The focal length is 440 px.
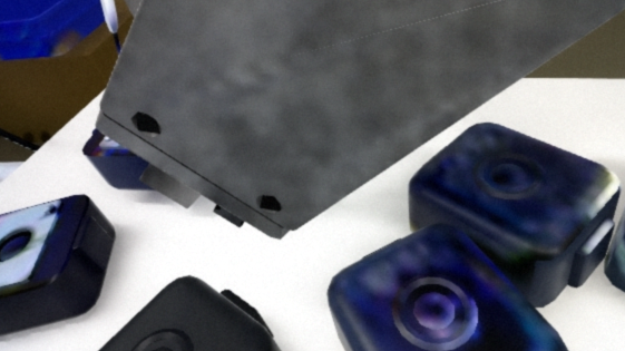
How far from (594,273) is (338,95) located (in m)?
0.12

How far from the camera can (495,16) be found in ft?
0.16

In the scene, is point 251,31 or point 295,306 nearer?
point 251,31

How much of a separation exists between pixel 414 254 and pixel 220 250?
0.280 feet

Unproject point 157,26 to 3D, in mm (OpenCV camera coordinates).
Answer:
(-22, -21, 63)

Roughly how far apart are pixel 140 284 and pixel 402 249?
10.7cm

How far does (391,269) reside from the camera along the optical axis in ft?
0.40

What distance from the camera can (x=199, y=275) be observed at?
17.0 cm

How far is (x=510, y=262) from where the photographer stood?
0.12m

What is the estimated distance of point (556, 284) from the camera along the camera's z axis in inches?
4.85

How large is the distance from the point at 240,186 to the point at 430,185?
7.7cm

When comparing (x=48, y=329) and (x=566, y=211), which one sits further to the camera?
(x=48, y=329)

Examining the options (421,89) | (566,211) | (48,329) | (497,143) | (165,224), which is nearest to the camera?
(421,89)

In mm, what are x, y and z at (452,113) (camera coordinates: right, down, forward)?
(19, -9, 60)

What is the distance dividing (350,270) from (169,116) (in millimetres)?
72

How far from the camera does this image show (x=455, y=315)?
4.26 inches

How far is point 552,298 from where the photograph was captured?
0.13 metres

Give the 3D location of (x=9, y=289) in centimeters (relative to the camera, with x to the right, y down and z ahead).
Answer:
(-10.4, 3.9, 15.4)

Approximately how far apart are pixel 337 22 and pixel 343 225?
0.12 meters

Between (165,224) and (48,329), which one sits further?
(165,224)

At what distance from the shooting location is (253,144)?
75 millimetres

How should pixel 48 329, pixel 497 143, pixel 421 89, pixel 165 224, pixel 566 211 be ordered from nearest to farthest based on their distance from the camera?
pixel 421 89, pixel 566 211, pixel 497 143, pixel 48 329, pixel 165 224

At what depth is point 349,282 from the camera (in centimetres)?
12.2
